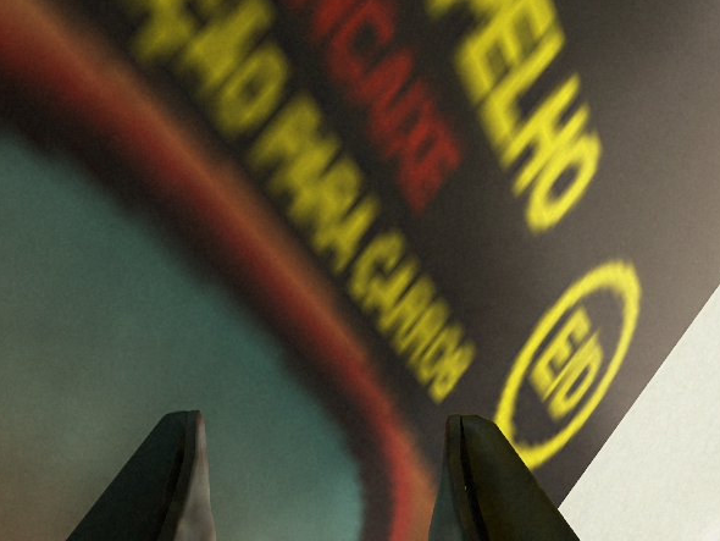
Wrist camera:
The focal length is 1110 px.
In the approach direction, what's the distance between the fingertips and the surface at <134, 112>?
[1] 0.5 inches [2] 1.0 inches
[1]

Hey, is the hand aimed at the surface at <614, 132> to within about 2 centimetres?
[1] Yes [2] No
[2]

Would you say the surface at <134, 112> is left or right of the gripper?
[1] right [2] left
[2]

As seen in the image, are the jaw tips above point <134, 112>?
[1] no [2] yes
[1]

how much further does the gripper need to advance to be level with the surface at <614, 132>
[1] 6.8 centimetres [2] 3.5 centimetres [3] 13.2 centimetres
[1]

